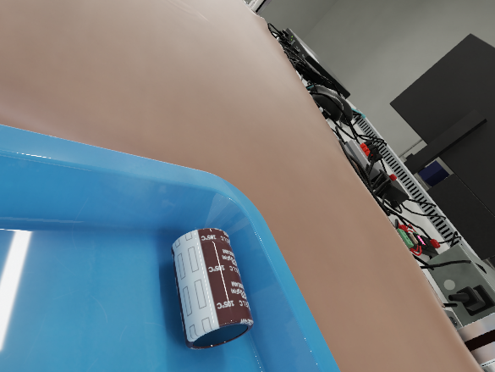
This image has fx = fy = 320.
physical length of the short electrolytic capacitor at pixel (217, 324) (meters):
0.05
true width of the short electrolytic capacitor at pixel (217, 324) (meters):
0.03
the short electrolytic capacitor at pixel (217, 324) distance to camera (meters):
0.12
